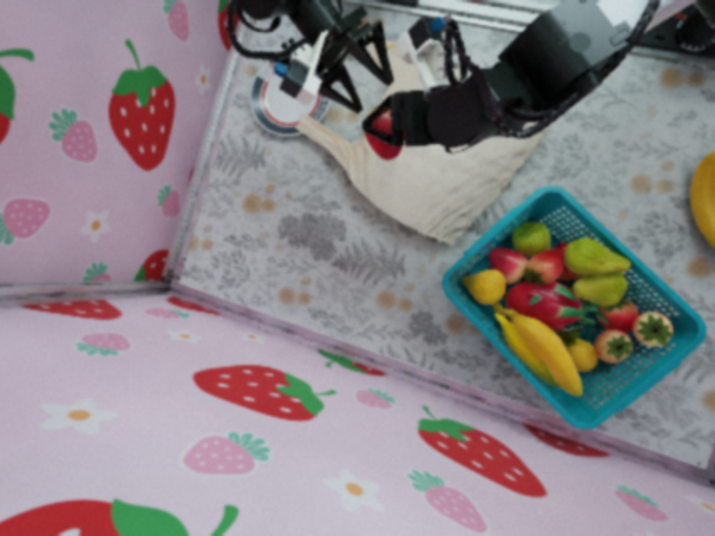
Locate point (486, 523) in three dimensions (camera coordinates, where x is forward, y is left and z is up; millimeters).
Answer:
(385, -132, -263)

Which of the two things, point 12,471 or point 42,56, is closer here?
point 12,471

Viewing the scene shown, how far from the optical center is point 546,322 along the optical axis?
0.659 metres

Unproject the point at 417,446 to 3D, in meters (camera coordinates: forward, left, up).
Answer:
(0.508, -0.081, -0.245)

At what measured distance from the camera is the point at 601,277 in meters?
0.634

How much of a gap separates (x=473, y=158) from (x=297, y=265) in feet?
1.366

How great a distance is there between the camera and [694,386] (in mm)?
699

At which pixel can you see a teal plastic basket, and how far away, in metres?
(695, 327), 0.608 metres

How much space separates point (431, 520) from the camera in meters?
0.360

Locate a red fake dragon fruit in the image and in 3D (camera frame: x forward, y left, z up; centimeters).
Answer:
[546,298], at (65.3, -32.6, -5.3)

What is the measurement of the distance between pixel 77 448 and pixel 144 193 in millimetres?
571

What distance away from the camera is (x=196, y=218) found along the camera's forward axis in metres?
0.838

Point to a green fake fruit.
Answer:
(593, 255)

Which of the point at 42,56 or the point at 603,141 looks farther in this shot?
the point at 603,141

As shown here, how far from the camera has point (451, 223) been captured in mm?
728

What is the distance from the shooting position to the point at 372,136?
1.718ft

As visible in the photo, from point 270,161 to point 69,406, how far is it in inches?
23.72

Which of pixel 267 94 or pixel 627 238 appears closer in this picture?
pixel 627 238

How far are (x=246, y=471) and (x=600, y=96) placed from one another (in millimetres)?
865

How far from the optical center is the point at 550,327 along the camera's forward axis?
66.7 centimetres
